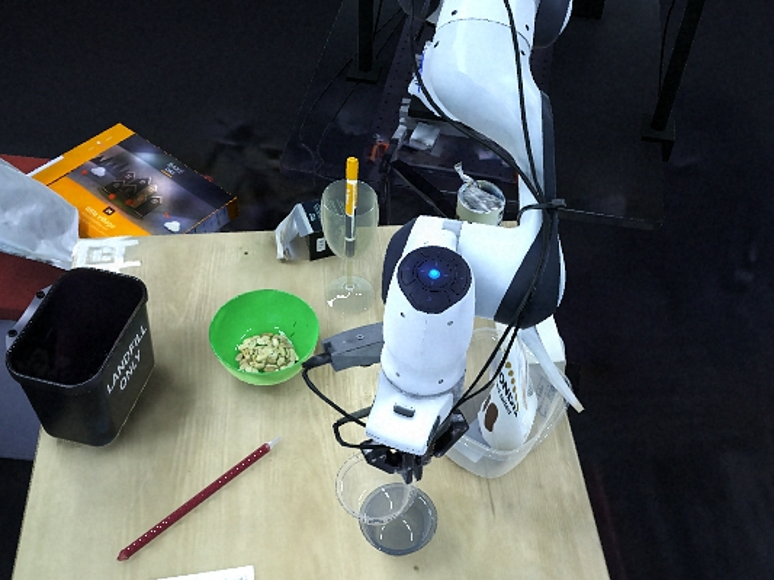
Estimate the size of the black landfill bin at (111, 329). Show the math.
Actual span ≈ 22.2 cm
Edges: (41, 424), (122, 273)
Apparent span = √((122 - 41)² + (424 - 273)²) = 171 px
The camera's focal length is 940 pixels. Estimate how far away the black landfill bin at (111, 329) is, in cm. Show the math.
Distance = focal length × actual span / apparent span = 940 × 22.2 / 171 = 122.0 cm
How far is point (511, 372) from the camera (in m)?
1.20
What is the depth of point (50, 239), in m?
1.62
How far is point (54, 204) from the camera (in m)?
1.64
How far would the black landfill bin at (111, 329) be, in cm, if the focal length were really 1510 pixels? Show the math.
Distance = focal length × actual span / apparent span = 1510 × 22.2 / 171 = 196.0 cm
